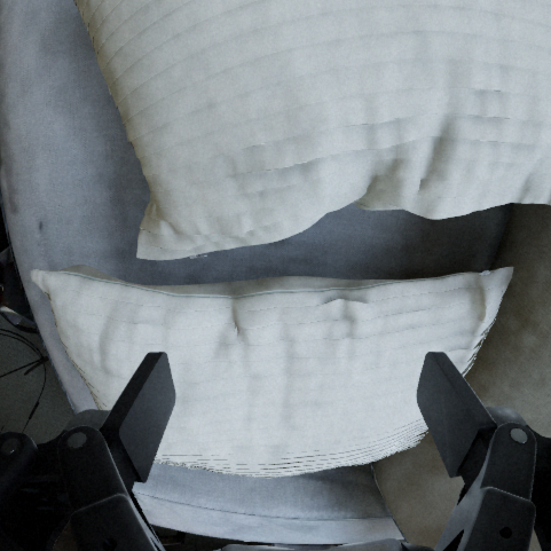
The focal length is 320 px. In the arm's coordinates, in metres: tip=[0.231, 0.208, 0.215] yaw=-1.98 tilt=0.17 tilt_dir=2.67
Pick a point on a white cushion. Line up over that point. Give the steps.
White cushion: pixel (275, 57)
Spot straight below the gripper: (290, 204)
Offset right in the image ≈ -0.009 m
Offset up in the image ≈ 0.105 m
Image right, in the arm's axes = (cos(yaw), sin(yaw)) = (cos(-1.98), sin(-1.98)) = (-0.398, -0.917)
Image up, in the arm's axes = (-sin(yaw), cos(yaw)) = (0.917, -0.398)
Move = offset right × image right + offset up × image up = -0.009 × (-0.398, -0.917) + 0.105 × (0.917, -0.398) = (0.100, -0.034) m
Target = tip + move = (0.231, 0.208) + (0.100, -0.034) = (0.331, 0.174) m
Distance to move = √(0.100² + (-0.034)²) = 0.106 m
Lined up to begin with (within 0.02 m)? 0.106 ≥ 0.02, so no
